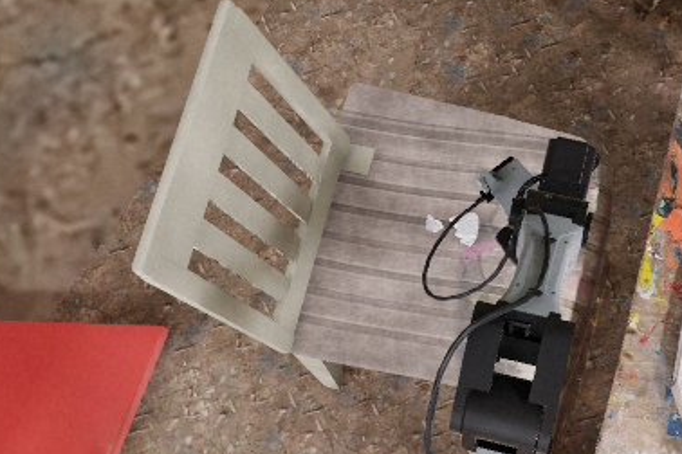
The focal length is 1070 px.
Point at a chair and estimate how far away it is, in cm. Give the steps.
Position in the image: (392, 155)
Edge pixels: (291, 352), (395, 91)
Size in pixels = √((395 − 291)² + (352 − 91)²) = 281 px
Physical size ≈ 42.2 cm
Depth = focal length × physical size ÷ size in pixels = 1070 × 42.2 ÷ 281 = 160.7 cm
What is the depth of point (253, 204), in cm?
136.5
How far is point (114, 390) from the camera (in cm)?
180.1
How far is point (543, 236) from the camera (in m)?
1.052
